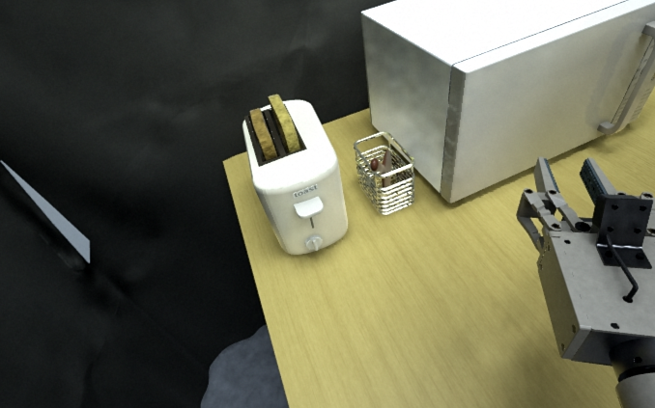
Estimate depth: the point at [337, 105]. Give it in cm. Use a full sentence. The point at [337, 105] sits 83.4 cm from the camera.
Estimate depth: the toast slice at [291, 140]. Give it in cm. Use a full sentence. The toast slice at [291, 140] sits 50.9 cm from the camera.
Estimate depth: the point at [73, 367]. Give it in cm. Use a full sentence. The point at [73, 367] sits 68.6 cm from the camera.
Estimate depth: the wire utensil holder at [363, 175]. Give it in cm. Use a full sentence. The wire utensil holder at [363, 175] sits 61.6 cm from the camera.
